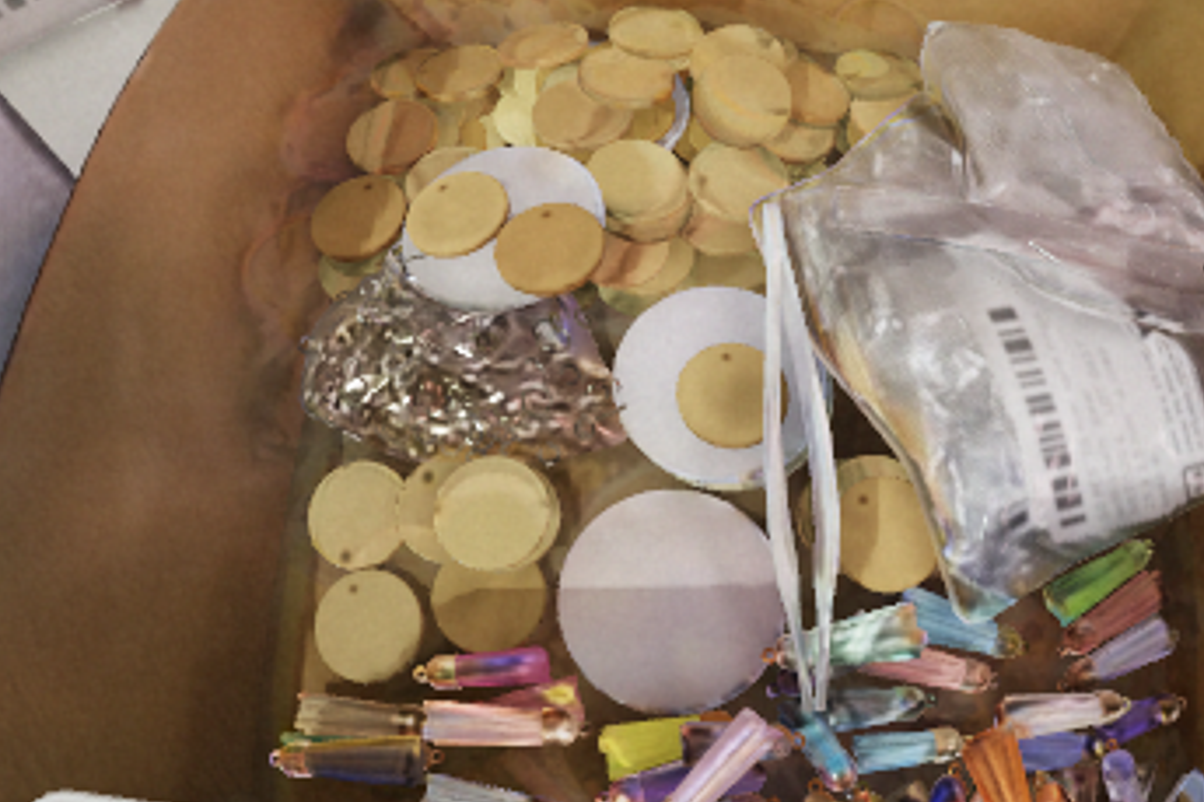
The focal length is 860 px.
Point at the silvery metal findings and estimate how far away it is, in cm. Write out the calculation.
Pixel: (516, 369)
Opposite edges: (416, 407), (608, 368)
Apparent size = sqrt((608 - 416)^2 + (407 - 368)^2) = 196 px
Actual size ≈ 4.6 cm
Depth = focal length * actual size / apparent size = 860 * 4.6 / 196 = 20.2 cm
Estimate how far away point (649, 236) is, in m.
0.20
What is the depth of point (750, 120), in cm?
21.1
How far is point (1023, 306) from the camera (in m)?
0.17
